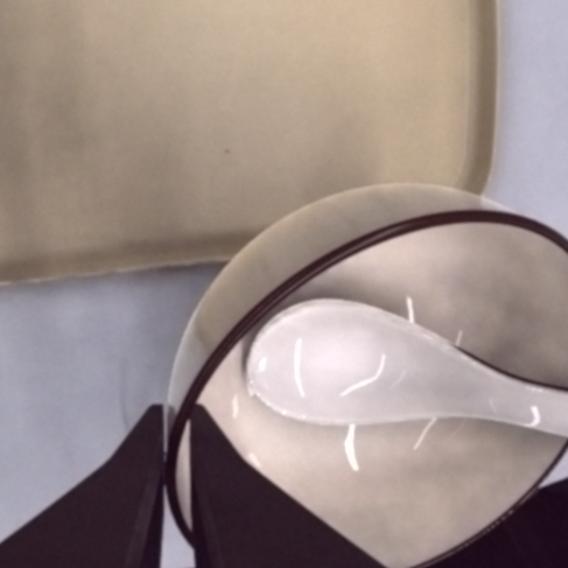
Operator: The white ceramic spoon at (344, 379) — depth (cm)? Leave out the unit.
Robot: 15.2
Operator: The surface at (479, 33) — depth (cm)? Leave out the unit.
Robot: 18.7
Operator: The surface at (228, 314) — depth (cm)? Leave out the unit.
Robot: 8.7
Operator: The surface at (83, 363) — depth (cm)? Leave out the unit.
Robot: 20.8
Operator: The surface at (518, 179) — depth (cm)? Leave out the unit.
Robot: 22.9
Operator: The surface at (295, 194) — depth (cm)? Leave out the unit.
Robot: 19.9
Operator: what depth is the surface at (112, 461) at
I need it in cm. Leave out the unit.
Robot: 7.2
